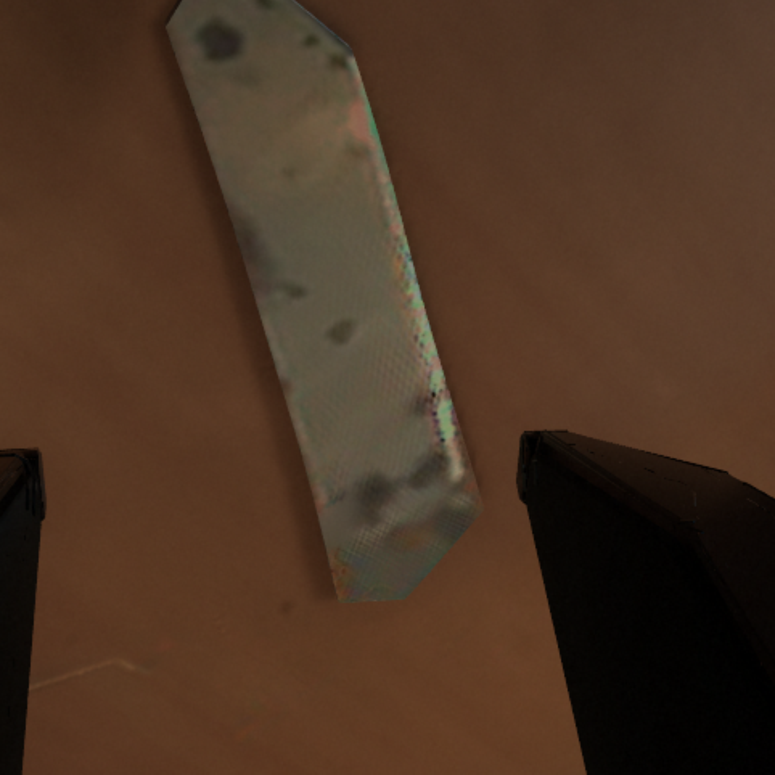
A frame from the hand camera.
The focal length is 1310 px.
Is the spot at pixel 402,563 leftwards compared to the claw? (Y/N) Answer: N.
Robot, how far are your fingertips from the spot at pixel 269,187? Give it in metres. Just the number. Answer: 0.041
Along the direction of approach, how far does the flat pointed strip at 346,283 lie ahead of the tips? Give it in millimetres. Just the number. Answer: 43
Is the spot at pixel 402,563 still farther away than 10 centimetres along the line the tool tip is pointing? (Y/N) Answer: N.
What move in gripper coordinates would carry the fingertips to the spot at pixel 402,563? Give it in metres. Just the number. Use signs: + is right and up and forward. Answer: 0.019, -0.050, 0.049
